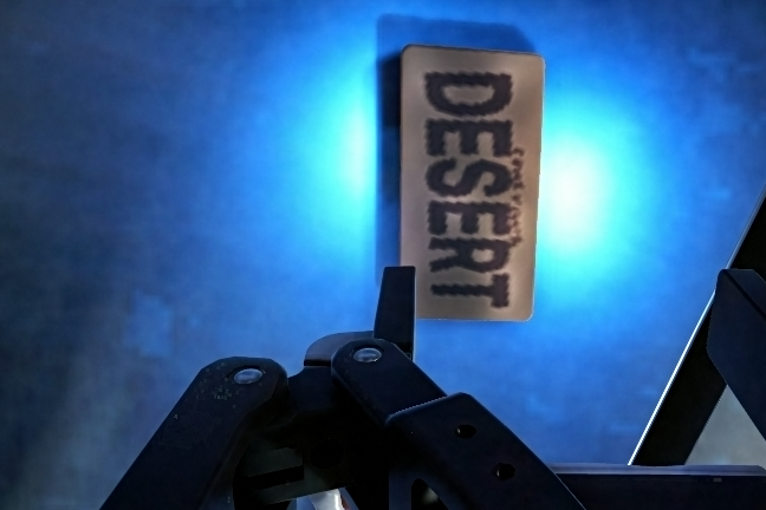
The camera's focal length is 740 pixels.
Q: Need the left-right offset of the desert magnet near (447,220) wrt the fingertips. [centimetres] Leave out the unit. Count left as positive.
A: 2.4
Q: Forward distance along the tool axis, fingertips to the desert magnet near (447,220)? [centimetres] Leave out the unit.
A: 6.0
